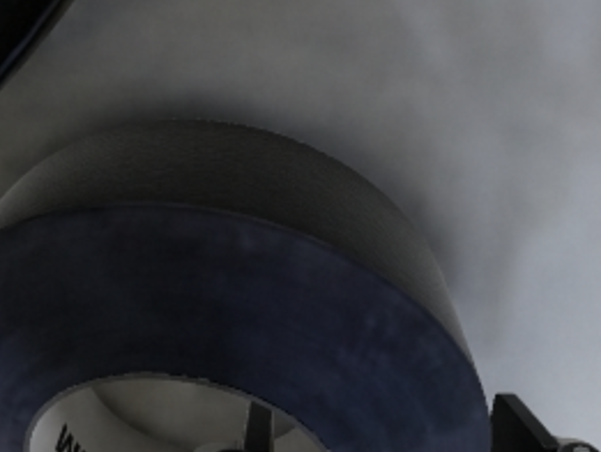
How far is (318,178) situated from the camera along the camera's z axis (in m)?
0.119

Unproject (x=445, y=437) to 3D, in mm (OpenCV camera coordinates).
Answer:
(33, 46, 117)

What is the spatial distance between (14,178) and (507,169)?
0.129 metres

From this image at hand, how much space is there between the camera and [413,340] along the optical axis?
0.104 meters

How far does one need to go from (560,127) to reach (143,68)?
103 millimetres

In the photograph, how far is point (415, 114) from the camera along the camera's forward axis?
0.437ft

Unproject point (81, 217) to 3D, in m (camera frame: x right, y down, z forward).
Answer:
(-0.037, -0.002, 0.092)

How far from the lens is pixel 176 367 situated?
0.107m

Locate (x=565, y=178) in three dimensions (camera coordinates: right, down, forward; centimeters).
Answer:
(7.0, -1.5, 14.0)

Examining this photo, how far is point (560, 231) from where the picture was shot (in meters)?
0.147

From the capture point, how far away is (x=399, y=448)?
0.119 metres

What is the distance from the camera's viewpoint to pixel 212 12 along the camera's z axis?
122 millimetres

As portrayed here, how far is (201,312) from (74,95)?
2.65 inches

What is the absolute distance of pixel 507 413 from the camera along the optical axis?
0.479 feet

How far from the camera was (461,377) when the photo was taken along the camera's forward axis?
4.29 inches

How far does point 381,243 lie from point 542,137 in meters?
0.059
